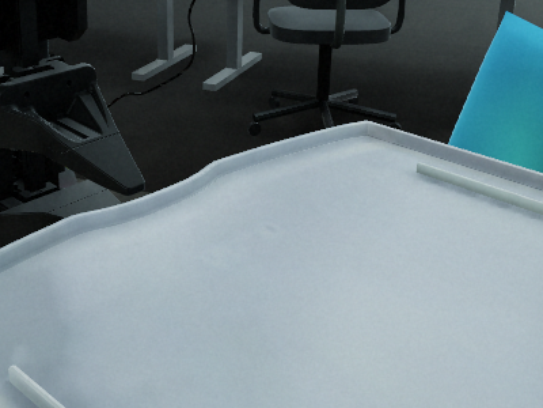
Operator: Is the camera more than 64 centimeters away from the surface at (x=59, y=276)? Answer yes or no.
Robot: no
Operator: Which is more close to camera, the surface at (x=69, y=362) or the surface at (x=436, y=176)?
Robot: the surface at (x=69, y=362)
Operator: Find the depth of the surface at (x=325, y=362). Use cm.
Robot: 24.5 centimeters
Operator: Compute the depth of the surface at (x=454, y=216) in camera coordinates. Use cm.
Robot: 33.6 centimeters
Operator: Tell me the distance between the camera and the surface at (x=148, y=347). Use cm.
Robot: 24.6 centimeters
Operator: camera to the surface at (x=69, y=98) distance pls
Use cm.
Robot: 38.2 centimeters
Operator: How far apart, point to point, are the surface at (x=69, y=98) and the surface at (x=69, y=362) (cm)?
Robot: 17.8 centimeters
